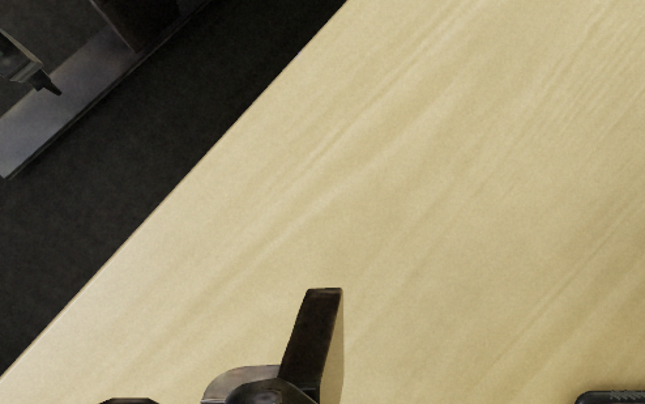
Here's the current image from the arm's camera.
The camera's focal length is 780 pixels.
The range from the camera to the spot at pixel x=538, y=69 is nineteen inches.
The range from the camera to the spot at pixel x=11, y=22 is forty-six inches.
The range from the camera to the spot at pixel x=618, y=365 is nineteen inches.
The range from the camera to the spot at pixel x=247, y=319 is eighteen inches.
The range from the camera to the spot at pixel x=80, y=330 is eighteen inches.
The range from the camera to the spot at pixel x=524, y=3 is nineteen inches.
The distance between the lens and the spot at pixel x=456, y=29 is eighteen inches.
